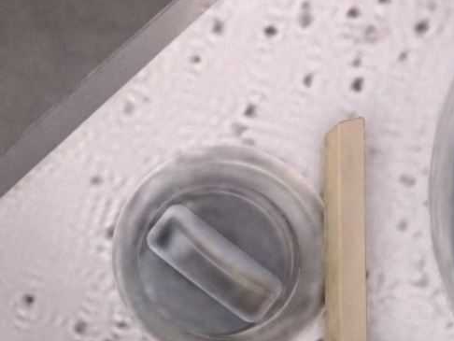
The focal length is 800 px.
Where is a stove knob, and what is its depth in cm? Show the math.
Position in the image: (213, 275)
Edge pixels: (181, 328), (251, 189)
Apparent size = √((251 − 181)² + (328 − 189)²) = 156 px
Real size ≈ 3.6 cm
Distance from the camera = focal length × real size / apparent size = 800 × 3.6 / 156 = 18.5 cm
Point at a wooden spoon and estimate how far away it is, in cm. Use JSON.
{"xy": [347, 318], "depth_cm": 18.3}
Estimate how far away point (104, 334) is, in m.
0.20
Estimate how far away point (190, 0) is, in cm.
31.7
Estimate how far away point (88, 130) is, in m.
0.19
